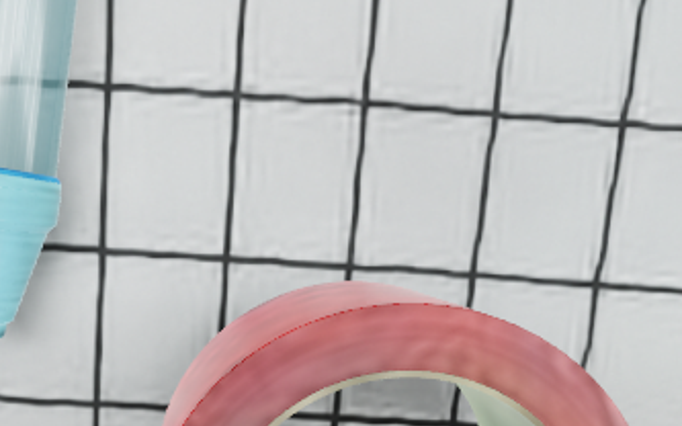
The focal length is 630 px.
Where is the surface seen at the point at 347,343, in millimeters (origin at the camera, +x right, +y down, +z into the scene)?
(1, 25, 117)

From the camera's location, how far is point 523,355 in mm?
125

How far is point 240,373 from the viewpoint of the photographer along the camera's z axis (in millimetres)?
113

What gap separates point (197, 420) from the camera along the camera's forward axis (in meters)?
0.111

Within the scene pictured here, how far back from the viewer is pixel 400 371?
4.71 inches

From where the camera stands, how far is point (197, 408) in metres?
0.111

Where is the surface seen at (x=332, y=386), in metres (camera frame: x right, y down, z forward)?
(-0.002, 0.033, 0.117)

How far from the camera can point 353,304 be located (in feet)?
0.406

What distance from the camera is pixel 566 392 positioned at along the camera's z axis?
12.7 centimetres

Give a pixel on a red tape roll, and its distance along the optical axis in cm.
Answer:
(541, 410), 12.6 cm

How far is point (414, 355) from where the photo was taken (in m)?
0.120
